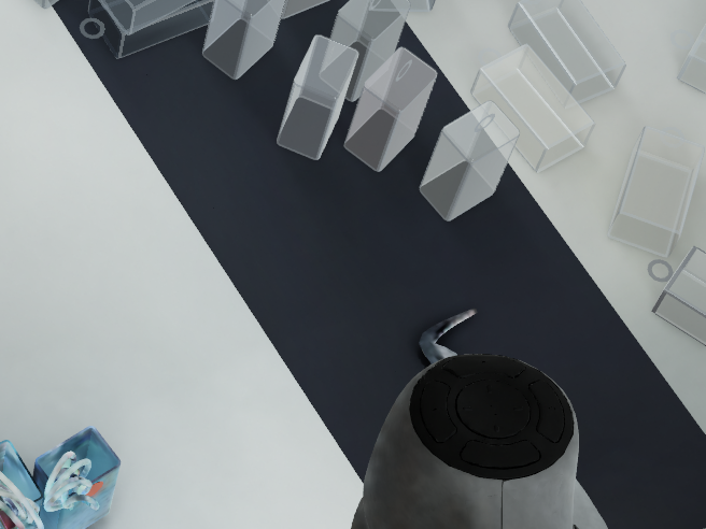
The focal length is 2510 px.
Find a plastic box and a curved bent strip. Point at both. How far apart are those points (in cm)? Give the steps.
Plastic box: pixel (669, 172), depth ≈ 161.1 cm
Curved bent strip: pixel (425, 339), depth ≈ 155.1 cm
Gap across the image ≈ 19.4 cm
Depth gap = 161.1 − 155.1 = 6.0 cm
Distance = √(gap across the image² + depth gap²) = √(19.4² + 6.0²) = 20.3 cm
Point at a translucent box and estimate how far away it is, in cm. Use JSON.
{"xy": [233, 27], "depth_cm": 160.6}
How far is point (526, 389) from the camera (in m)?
1.058
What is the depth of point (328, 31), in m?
1.675
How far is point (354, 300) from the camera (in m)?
1.571
